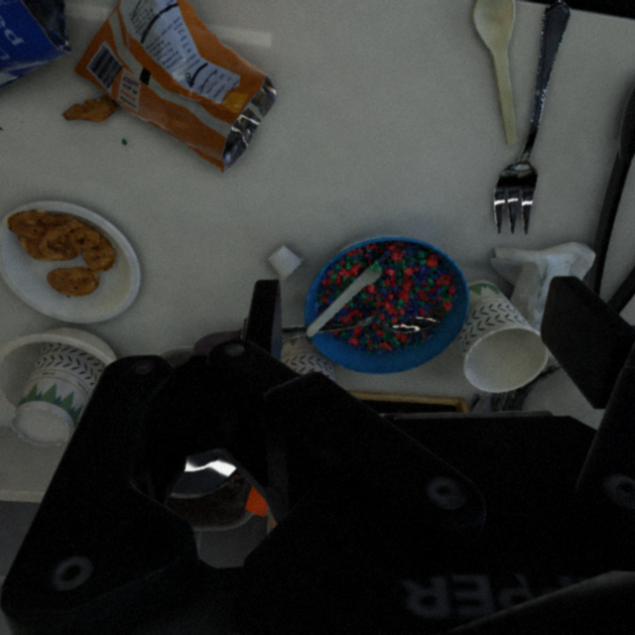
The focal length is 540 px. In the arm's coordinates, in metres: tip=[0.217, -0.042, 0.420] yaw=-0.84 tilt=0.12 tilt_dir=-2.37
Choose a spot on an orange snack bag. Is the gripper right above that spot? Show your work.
Orange snack bag: at (170, 91)
Going straight down, the gripper lands at: (337, 62)
Gap right in the image ≈ -0.139 m
Gap up in the image ≈ -0.010 m
Image right, in the arm's axes = (cos(yaw), sin(yaw)) = (cos(-0.84), sin(-0.84)) = (0.667, -0.745)
Image up, in the arm's axes = (-sin(yaw), cos(yaw)) = (0.745, 0.667)
Move = gap right · image right + gap up · image up = -0.139 · (0.667, -0.745) + (-0.010) · (0.745, 0.667) = (-0.100, 0.097) m
Goal = tip + move = (0.217, -0.042) + (-0.100, 0.097) = (0.117, 0.055) m
Distance to move = √((-0.100)² + 0.097²) = 0.139 m
Lined up (within 0.02 m)? 0.139 ≥ 0.02, so no
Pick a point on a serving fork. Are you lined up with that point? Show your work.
Serving fork: at (559, 10)
Going straight down, the gripper lands at: (337, 62)
Gap right in the image ≈ 0.194 m
Gap up in the image ≈ 0.044 m
Image right, in the arm's axes = (cos(yaw), sin(yaw)) = (cos(-0.84), sin(-0.84)) = (0.667, -0.745)
Image up, in the arm's axes = (-sin(yaw), cos(yaw)) = (0.745, 0.667)
Move = gap right · image right + gap up · image up = 0.194 · (0.667, -0.745) + 0.044 · (0.745, 0.667) = (0.162, -0.115) m
Goal = tip + move = (0.217, -0.042) + (0.162, -0.115) = (0.379, -0.157) m
Distance to move = √(0.162² + (-0.115)²) = 0.199 m
Lined up (within 0.02 m)? 0.199 ≥ 0.02, so no
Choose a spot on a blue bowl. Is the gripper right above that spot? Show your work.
Blue bowl: at (327, 348)
Going straight down, the gripper lands at: (337, 62)
Gap right in the image ≈ -0.006 m
Gap up in the image ≈ -0.287 m
Image right, in the arm's axes = (cos(yaw), sin(yaw)) = (cos(-0.84), sin(-0.84)) = (0.667, -0.745)
Image up, in the arm's axes = (-sin(yaw), cos(yaw)) = (0.745, 0.667)
Move = gap right · image right + gap up · image up = -0.006 · (0.667, -0.745) + (-0.287) · (0.745, 0.667) = (-0.218, -0.187) m
Goal = tip + move = (0.217, -0.042) + (-0.218, -0.187) = (-0.001, -0.229) m
Distance to move = √((-0.218)² + (-0.187)²) = 0.287 m
Lined up (within 0.02 m)? 0.287 ≥ 0.02, so no
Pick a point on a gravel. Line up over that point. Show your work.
Gravel: at (404, 291)
Going straight down, the gripper lands at: (337, 62)
Gap right in the image ≈ 0.076 m
Gap up in the image ≈ -0.220 m
Image right, in the arm's axes = (cos(yaw), sin(yaw)) = (cos(-0.84), sin(-0.84)) = (0.667, -0.745)
Image up, in the arm's axes = (-sin(yaw), cos(yaw)) = (0.745, 0.667)
Move = gap right · image right + gap up · image up = 0.076 · (0.667, -0.745) + (-0.220) · (0.745, 0.667) = (-0.113, -0.203) m
Goal = tip + move = (0.217, -0.042) + (-0.113, -0.203) = (0.104, -0.245) m
Distance to move = √((-0.113)² + (-0.203)²) = 0.232 m
Lined up already (within 0.02 m)? 0.232 ≥ 0.02, so no
